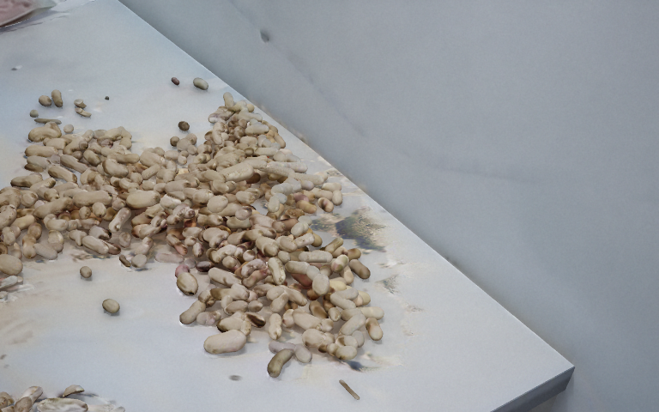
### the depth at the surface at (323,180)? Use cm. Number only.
97.7

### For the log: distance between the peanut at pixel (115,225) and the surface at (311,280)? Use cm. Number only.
21.3

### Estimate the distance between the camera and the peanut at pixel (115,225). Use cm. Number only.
80.4

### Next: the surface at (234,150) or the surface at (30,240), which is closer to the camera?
surface at (30,240)

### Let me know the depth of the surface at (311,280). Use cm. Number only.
77.8

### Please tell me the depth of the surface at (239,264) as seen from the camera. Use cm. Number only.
80.9

